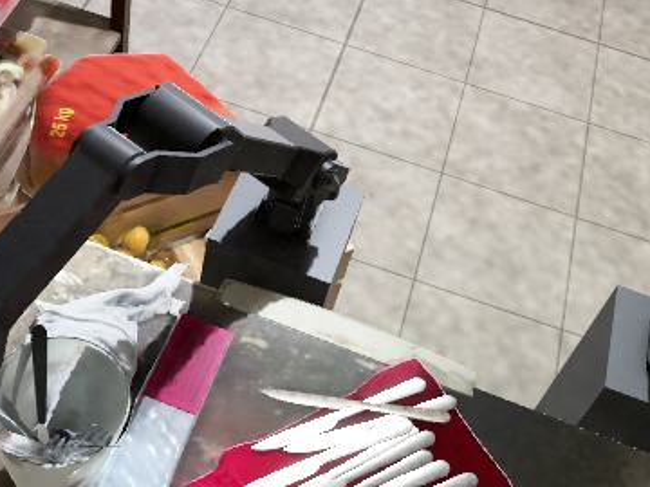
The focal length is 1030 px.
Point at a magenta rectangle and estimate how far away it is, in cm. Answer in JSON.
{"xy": [190, 383], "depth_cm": 95.8}
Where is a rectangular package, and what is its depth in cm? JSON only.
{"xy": [141, 455], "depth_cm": 90.5}
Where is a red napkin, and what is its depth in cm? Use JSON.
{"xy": [455, 435], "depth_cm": 98.6}
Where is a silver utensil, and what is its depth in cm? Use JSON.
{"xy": [275, 482], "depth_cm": 91.5}
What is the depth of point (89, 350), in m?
0.849
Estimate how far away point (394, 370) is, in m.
1.024
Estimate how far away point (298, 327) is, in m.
1.041
